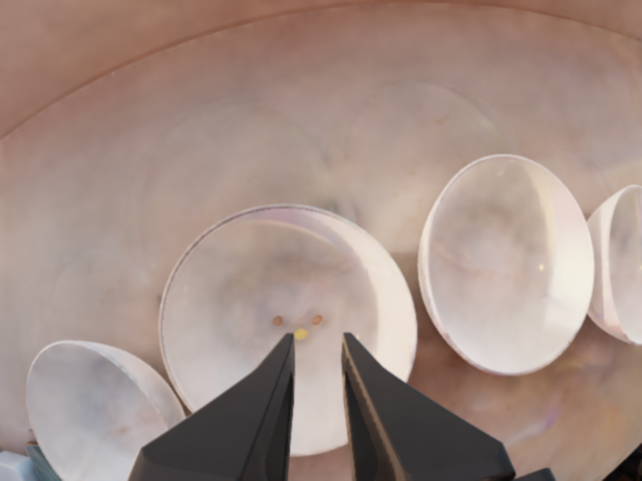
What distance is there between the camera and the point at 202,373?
148 millimetres

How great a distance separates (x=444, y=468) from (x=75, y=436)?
0.243 metres

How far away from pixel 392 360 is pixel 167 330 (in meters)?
0.110

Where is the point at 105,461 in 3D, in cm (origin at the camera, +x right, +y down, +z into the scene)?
(-15.3, 15.7, 14.6)

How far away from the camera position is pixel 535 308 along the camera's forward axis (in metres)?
0.171

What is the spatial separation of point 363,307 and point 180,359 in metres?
0.103

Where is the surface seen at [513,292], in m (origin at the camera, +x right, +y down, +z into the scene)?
(0.132, 0.035, 0.185)

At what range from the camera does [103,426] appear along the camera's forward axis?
16.3 cm

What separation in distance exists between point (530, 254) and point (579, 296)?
4.9cm

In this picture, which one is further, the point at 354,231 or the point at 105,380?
the point at 105,380

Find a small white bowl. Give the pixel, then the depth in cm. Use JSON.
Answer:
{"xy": [522, 293], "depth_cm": 18.2}

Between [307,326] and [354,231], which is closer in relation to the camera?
[354,231]

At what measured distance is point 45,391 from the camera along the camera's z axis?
0.433 feet

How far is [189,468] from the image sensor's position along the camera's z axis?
3.6cm

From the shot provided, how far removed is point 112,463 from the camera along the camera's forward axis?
14.8cm

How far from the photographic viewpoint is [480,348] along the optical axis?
161mm

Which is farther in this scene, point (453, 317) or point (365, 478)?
point (453, 317)

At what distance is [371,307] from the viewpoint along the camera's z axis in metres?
0.169
